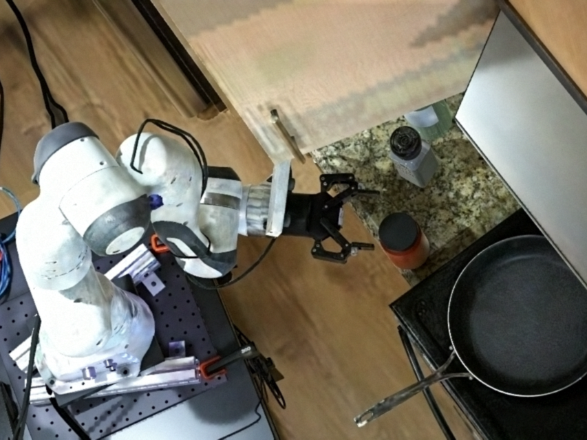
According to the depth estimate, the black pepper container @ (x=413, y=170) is 4.36 m from the camera.
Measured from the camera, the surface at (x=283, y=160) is 3.89 m away.
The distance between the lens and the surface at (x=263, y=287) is 5.44 m.
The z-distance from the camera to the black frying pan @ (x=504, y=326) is 4.30 m.
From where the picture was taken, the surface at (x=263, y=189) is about 4.36 m away.
